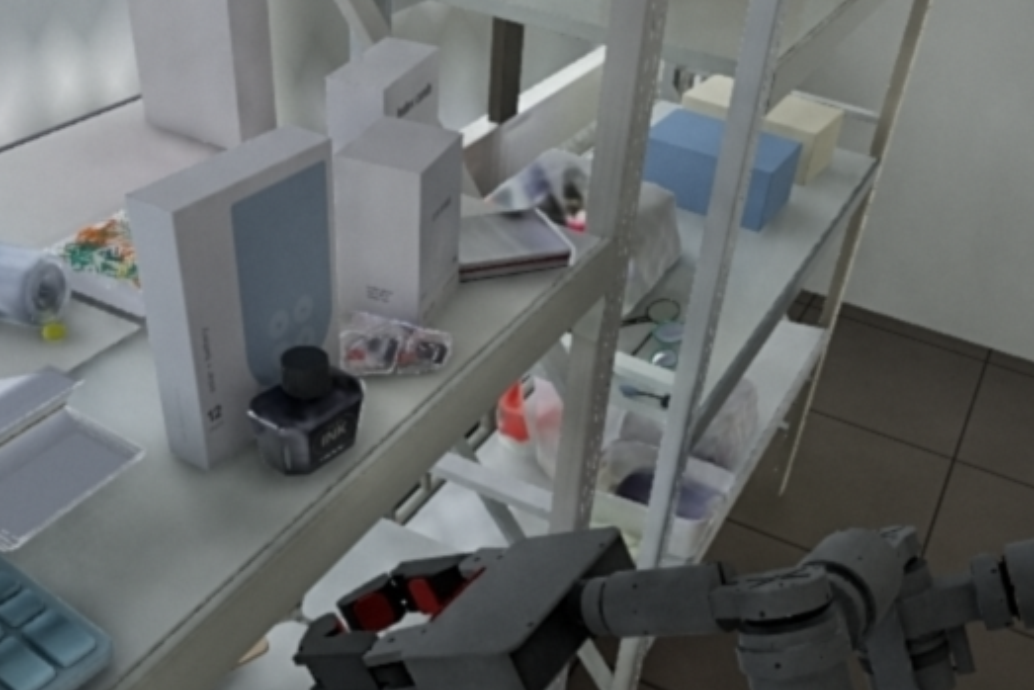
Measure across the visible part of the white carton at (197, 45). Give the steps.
True size ≈ 12.2 cm
Edges: (134, 51), (270, 40)
Apparent size = √((270 − 134)² + (51 − 40)²) = 136 px
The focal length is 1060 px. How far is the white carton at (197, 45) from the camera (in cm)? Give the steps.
Depth = focal length × true size / apparent size = 1060 × 12.2 / 136 = 95.1 cm
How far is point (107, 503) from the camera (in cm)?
57.6
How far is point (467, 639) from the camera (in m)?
0.760
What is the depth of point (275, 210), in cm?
56.8
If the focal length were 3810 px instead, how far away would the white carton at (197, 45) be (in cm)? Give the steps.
Depth = focal length × true size / apparent size = 3810 × 12.2 / 136 = 341.8 cm
